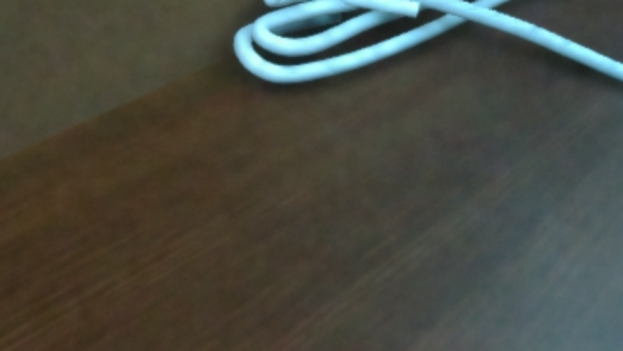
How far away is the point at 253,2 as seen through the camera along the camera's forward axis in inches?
12.67

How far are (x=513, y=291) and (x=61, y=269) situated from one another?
0.428 feet

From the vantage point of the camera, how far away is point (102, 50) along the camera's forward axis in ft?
0.901

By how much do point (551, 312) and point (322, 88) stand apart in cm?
13.9

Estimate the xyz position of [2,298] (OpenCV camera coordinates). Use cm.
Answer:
(-8.2, 3.2, 21.4)

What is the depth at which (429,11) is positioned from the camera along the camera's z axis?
1.208ft

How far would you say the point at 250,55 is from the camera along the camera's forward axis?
29.7cm

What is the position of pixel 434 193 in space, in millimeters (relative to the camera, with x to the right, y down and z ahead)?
(43, 6, 250)

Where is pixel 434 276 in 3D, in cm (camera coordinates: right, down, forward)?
(3.7, 3.0, 21.9)

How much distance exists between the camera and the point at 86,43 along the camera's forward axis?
268 millimetres

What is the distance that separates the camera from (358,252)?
22.7 cm

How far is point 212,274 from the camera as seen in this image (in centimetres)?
22.0

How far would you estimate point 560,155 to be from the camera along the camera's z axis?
0.268 meters

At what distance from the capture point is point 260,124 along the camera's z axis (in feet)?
0.926
